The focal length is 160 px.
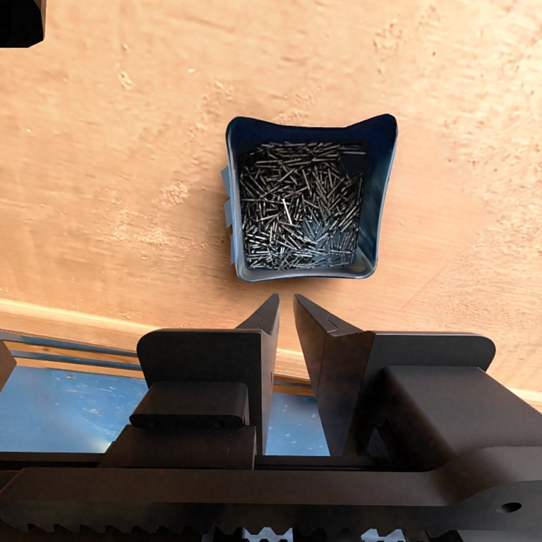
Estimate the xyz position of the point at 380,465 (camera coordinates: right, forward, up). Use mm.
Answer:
(23, 34, -41)

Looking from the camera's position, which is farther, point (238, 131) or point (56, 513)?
point (238, 131)

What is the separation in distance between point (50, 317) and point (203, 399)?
0.844ft

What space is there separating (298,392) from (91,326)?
679 millimetres

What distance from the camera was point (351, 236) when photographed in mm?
141

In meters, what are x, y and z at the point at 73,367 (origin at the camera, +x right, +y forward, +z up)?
(-0.726, 0.591, -0.353)

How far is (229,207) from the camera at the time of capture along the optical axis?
11.0cm

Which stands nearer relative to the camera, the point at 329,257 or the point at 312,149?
the point at 312,149

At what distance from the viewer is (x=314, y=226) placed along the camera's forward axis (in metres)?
0.141

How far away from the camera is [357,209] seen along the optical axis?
0.135 m

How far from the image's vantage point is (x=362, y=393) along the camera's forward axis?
4.1 centimetres

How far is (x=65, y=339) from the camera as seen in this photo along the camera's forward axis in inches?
7.06

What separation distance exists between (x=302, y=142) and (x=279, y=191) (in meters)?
0.038

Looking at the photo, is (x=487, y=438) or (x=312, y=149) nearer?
(x=487, y=438)

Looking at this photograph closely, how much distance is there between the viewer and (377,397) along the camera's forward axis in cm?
3.9

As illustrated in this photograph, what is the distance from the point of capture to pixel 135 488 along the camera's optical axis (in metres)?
0.023

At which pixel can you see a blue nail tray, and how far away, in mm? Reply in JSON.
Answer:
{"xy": [378, 136], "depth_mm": 110}

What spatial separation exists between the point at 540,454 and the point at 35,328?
0.332 metres

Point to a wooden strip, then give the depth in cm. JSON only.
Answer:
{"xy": [123, 370], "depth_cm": 59.4}
